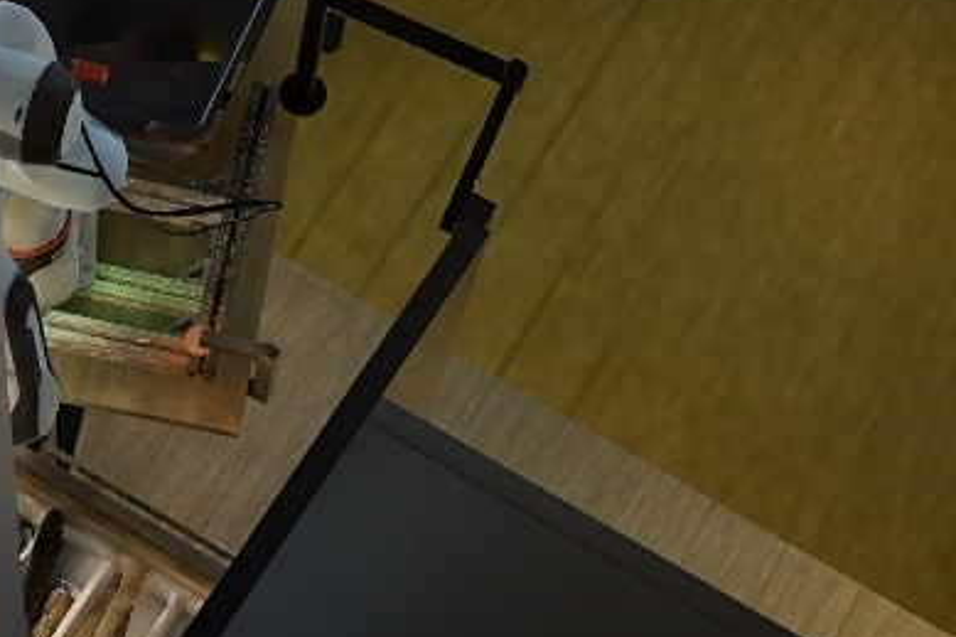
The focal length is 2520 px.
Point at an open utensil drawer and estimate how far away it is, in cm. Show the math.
Position in the image: (190, 566)
Endpoints: (103, 538), (130, 492)
Apparent span = sqrt((130 - 103)^2 + (538 - 492)^2) = 53 px
Physical span: about 6.7 cm
Depth = focal length * physical span / apparent span = 2520 * 6.7 / 53 = 318.6 cm
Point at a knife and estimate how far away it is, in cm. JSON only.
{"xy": [35, 569], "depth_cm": 314.9}
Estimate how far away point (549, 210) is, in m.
4.354
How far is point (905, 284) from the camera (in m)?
4.353
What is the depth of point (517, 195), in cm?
436.2
